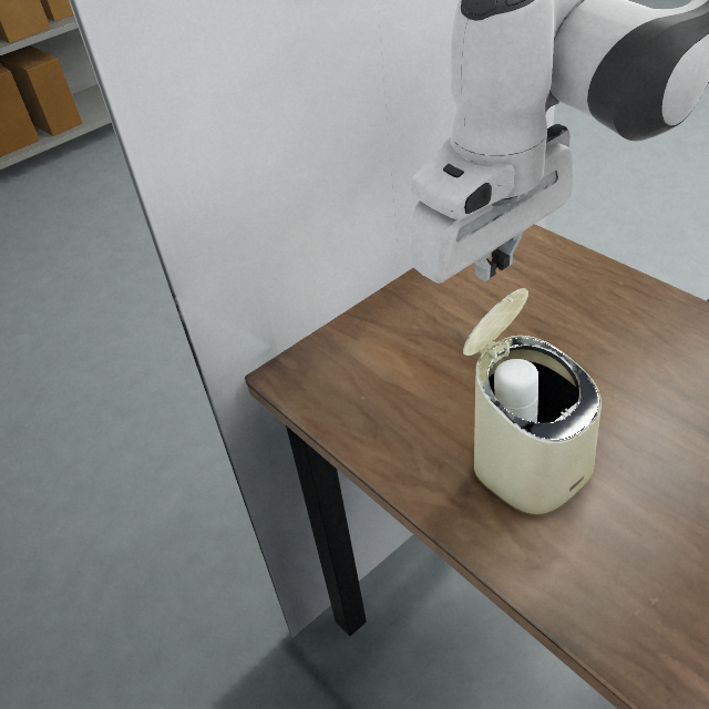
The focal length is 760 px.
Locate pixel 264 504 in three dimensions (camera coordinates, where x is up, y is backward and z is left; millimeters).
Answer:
(-262, -1323, 158)

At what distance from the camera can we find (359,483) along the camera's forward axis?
0.98 m

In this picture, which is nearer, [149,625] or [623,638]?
[623,638]

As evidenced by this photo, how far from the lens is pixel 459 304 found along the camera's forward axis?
47.46 inches

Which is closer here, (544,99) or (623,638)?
(544,99)

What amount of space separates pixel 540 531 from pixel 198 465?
4.197 ft

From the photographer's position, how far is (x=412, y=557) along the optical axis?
68.17 inches

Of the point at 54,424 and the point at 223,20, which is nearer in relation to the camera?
the point at 223,20

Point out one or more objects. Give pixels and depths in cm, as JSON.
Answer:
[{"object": "cream colored bin", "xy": [525, 480], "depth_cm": 86.9}]

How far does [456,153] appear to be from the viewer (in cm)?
69.9

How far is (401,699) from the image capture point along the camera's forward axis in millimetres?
1502

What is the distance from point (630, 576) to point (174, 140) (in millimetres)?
711

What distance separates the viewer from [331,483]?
50.39 inches

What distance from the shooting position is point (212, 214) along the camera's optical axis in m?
0.96

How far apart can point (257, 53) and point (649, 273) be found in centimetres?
182.1

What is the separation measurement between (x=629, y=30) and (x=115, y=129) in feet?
1.72

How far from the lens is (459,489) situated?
0.94 meters

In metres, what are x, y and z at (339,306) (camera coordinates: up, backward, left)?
(0.077, -1.207, 0.024)
